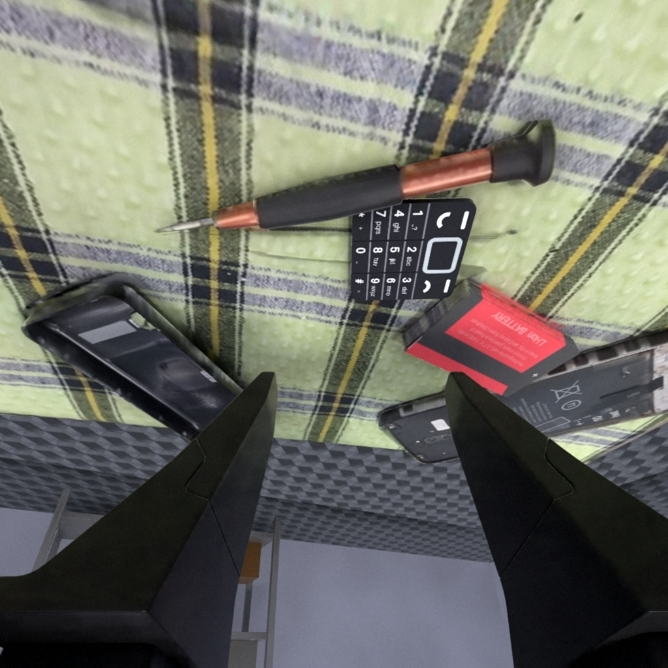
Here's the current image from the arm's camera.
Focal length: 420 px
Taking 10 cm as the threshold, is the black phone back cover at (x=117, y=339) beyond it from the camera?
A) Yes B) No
A)
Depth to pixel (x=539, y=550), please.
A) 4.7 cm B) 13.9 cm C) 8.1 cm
C)
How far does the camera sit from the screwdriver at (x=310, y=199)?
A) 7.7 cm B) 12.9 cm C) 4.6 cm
B)
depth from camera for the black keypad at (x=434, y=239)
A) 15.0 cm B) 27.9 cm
A)
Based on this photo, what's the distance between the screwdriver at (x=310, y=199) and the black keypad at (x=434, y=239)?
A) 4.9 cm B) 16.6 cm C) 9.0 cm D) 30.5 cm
A)
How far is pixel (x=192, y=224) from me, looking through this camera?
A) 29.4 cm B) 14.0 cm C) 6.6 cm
B)
